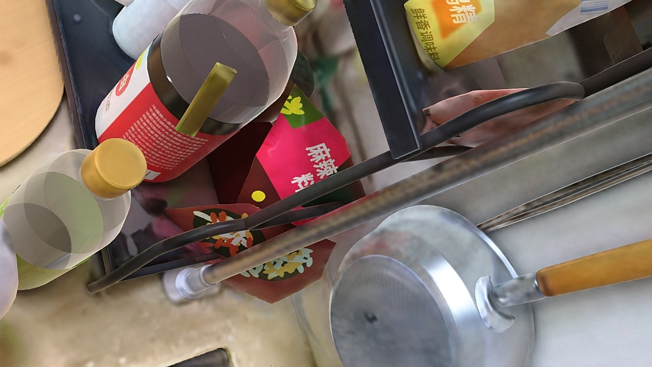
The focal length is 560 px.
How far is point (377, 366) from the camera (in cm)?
51.5
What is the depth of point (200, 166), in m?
0.629
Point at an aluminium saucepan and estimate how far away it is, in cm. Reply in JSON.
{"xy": [443, 304], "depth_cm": 45.5}
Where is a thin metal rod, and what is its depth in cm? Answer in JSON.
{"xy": [495, 220], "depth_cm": 49.3}
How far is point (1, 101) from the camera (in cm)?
52.4
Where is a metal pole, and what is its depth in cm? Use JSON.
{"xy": [505, 146], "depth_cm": 33.8}
